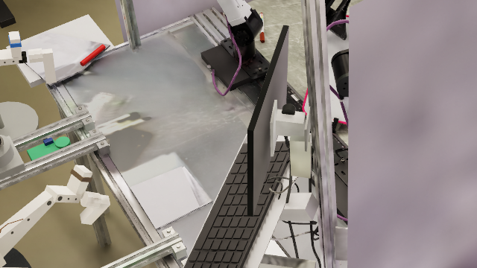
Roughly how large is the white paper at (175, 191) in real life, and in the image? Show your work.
Actual size ≈ 15.7 cm
Edge pixels: (143, 208), (196, 181)
Size in the image = √((196 - 143)² + (208 - 181)²) = 59 px
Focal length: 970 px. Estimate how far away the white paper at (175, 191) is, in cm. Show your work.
Distance from the camera = focal length · actual size / size in the image = 970 · 15.7 / 59 = 258.1 cm
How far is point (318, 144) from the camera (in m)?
1.80
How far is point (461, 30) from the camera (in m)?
1.74
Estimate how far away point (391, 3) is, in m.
1.58
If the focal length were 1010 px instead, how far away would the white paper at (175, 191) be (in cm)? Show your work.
Distance from the camera = focal length · actual size / size in the image = 1010 · 15.7 / 59 = 268.8 cm
